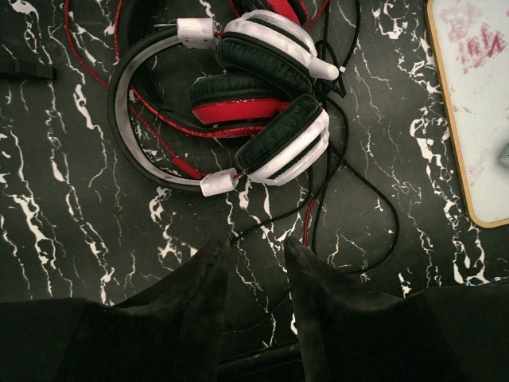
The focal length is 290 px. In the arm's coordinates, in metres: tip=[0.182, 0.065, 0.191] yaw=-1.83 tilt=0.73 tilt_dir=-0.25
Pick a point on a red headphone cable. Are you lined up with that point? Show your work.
Red headphone cable: at (182, 166)
Spot straight below the gripper: (256, 192)
Error right in the picture ≈ -0.084 m
Error up in the picture ≈ 0.033 m
Picture right, in the arm's axes = (cos(yaw), sin(yaw)) = (cos(-1.83), sin(-1.83)) = (-0.256, -0.967)
Picture up, in the arm's axes = (-sin(yaw), cos(yaw)) = (0.967, -0.256)
Move = error right × picture right + error up × picture up = -0.084 × (-0.256, -0.967) + 0.033 × (0.967, -0.256) = (0.053, 0.073) m
Goal = tip + move = (0.182, 0.065) + (0.053, 0.073) = (0.235, 0.138) m
Length of the move = √(0.053² + 0.073²) = 0.090 m
Lined up (within 0.02 m)? 0.090 ≥ 0.02, so no
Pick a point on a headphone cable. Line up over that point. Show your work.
Headphone cable: at (320, 93)
Spot straight below the gripper: (256, 192)
Error right in the picture ≈ 0.074 m
Error up in the picture ≈ 0.107 m
Picture right, in the arm's axes = (cos(yaw), sin(yaw)) = (cos(-1.83), sin(-1.83)) = (-0.256, -0.967)
Picture up, in the arm's axes = (-sin(yaw), cos(yaw)) = (0.967, -0.256)
Move = error right × picture right + error up × picture up = 0.074 × (-0.256, -0.967) + 0.107 × (0.967, -0.256) = (0.085, -0.099) m
Goal = tip + move = (0.182, 0.065) + (0.085, -0.099) = (0.267, -0.034) m
Length of the move = √(0.085² + (-0.099)²) = 0.130 m
Lined up before moving (within 0.02 m)? 0.130 ≥ 0.02, so no
